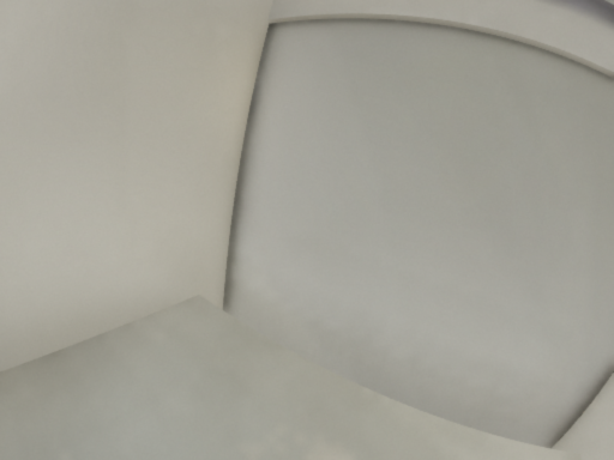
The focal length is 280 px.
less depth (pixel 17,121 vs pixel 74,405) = pixel 17,121
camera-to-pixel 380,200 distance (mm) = 224
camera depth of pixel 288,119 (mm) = 253
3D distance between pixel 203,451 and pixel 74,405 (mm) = 91
